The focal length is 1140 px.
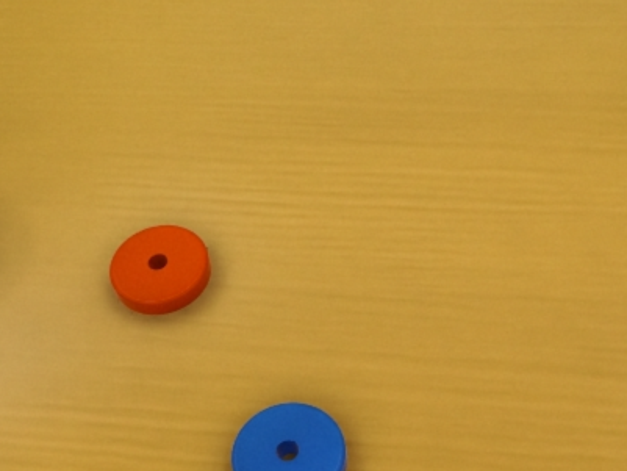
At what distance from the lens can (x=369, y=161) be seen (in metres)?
0.461

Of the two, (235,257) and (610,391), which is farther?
(235,257)

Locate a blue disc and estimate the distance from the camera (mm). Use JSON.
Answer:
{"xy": [249, 462], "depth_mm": 370}

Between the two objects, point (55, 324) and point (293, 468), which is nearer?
point (293, 468)

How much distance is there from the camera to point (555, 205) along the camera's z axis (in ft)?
1.424

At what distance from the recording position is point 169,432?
15.42 inches

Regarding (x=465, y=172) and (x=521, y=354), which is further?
(x=465, y=172)

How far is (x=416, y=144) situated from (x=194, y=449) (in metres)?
0.158

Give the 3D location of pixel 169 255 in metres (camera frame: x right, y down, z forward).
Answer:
(-0.054, 0.008, 0.430)

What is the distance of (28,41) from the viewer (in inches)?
21.12

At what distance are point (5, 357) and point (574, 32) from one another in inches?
10.75

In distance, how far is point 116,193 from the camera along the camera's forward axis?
1.533 ft

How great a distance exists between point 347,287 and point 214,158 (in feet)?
0.294

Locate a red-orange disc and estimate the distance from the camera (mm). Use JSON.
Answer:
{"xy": [155, 268], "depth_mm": 436}

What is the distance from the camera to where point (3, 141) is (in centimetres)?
49.5

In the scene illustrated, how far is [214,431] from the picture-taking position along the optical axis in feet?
1.279

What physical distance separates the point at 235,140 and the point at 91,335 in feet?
0.352

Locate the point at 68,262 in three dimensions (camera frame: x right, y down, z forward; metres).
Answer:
(-0.096, 0.010, 0.447)

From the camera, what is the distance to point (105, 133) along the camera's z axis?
49.0 centimetres
